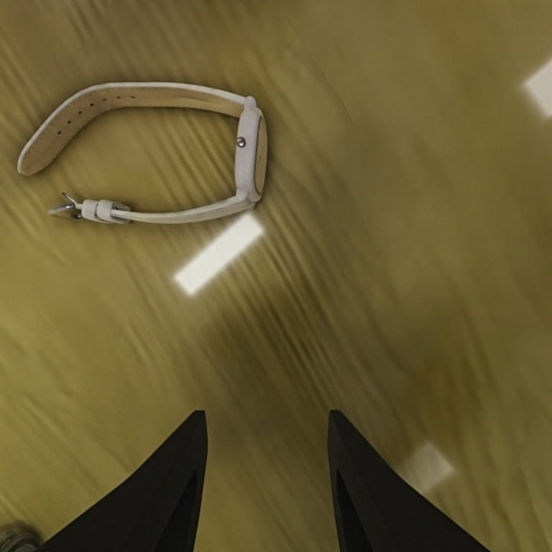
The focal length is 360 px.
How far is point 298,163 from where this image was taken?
0.159 m

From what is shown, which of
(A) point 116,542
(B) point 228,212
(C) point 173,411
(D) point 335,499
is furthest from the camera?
(C) point 173,411

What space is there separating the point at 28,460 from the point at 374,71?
0.242m

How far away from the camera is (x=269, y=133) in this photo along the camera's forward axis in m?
0.157

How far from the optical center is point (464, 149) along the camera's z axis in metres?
0.160

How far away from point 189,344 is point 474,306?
136 mm

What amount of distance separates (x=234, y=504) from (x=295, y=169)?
0.166m

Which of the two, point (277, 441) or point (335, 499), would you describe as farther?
point (277, 441)

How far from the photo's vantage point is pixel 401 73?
15.5cm

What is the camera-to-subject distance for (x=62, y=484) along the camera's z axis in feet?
0.576

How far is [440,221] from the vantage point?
0.537 ft

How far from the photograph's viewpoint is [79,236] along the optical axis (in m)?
0.161

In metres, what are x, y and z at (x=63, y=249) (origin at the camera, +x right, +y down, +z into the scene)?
(-0.096, -0.012, 0.161)

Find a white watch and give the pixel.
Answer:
(45, 149)

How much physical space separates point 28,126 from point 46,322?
0.284 feet

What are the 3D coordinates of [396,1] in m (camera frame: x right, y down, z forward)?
(0.051, -0.116, 0.152)

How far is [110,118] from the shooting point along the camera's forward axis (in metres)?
0.155

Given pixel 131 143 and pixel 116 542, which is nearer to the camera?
pixel 116 542
